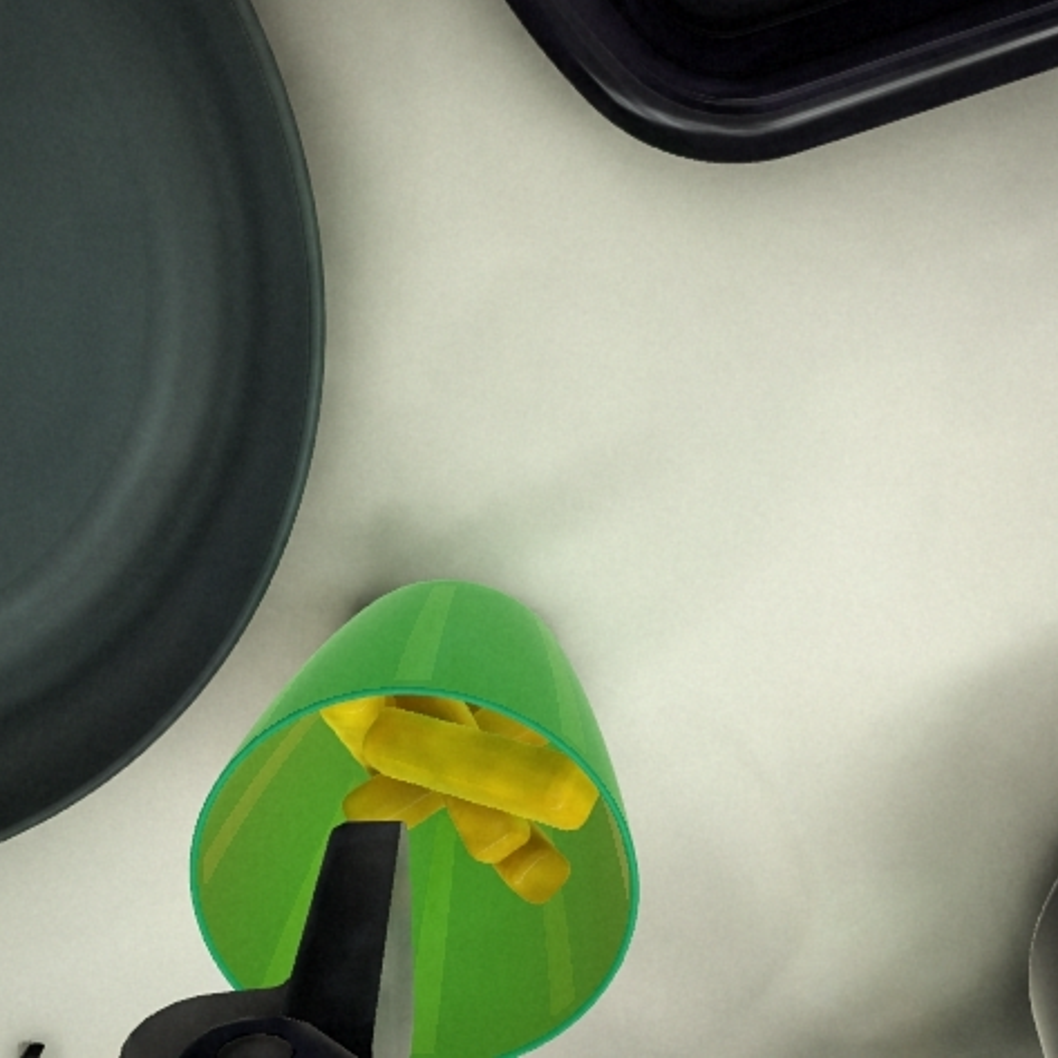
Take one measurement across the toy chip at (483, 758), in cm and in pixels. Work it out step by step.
Actual span ≈ 1.3 cm
Endpoints: (470, 800), (491, 733)
Apparent span = √((491 − 470)² + (800 − 733)²) = 70 px
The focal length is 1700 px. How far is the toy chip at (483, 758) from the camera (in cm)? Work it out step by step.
Depth = focal length × actual span ÷ apparent span = 1700 × 1.3 ÷ 70 = 31.6 cm
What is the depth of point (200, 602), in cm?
33.8
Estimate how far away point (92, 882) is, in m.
0.39
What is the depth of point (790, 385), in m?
0.34
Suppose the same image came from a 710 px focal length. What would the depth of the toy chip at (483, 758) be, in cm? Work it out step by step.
Depth = focal length × actual span ÷ apparent span = 710 × 1.3 ÷ 70 = 13.2 cm
